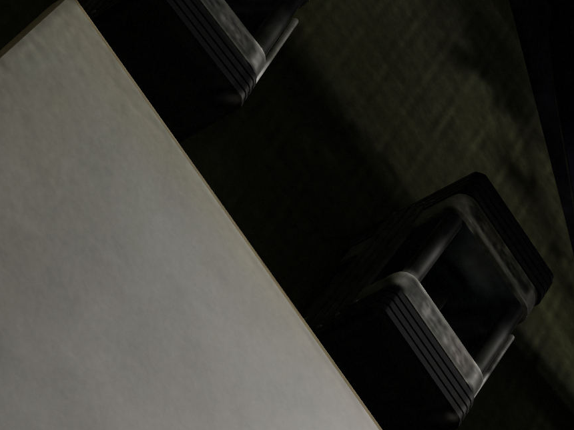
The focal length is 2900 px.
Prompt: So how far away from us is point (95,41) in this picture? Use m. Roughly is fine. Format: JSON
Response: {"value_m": 2.0}

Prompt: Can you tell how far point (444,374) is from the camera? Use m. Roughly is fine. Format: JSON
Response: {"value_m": 2.7}

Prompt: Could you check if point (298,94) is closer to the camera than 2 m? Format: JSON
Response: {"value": false}

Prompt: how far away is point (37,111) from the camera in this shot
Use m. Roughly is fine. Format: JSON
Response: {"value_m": 1.9}

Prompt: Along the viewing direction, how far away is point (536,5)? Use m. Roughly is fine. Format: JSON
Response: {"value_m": 2.9}

